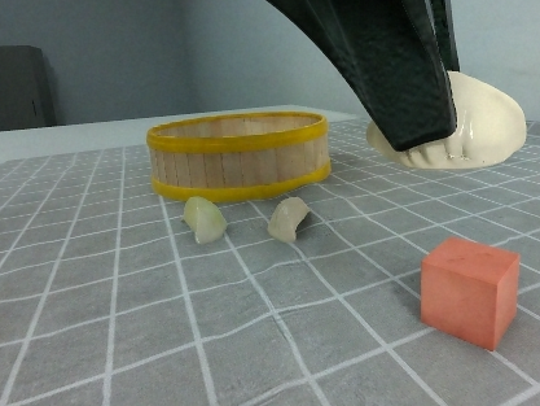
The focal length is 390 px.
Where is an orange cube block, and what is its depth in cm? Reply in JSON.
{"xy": [459, 289], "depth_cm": 17.6}
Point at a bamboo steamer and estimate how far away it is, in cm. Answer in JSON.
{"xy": [245, 153], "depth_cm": 38.7}
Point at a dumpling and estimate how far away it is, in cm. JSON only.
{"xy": [280, 225], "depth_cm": 30.0}
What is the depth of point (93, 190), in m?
0.465
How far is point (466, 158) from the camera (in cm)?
12.7
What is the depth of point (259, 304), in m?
0.212
